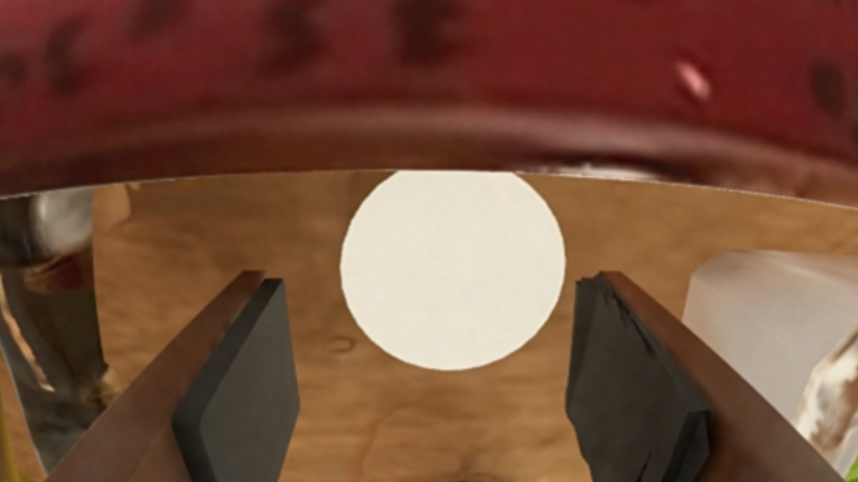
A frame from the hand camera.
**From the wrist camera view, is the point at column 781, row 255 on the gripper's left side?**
no

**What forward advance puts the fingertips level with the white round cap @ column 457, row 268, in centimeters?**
1.2

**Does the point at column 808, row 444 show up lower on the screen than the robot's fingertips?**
yes

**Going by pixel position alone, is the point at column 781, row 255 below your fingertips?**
no

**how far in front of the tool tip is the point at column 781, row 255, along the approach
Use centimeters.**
0.7

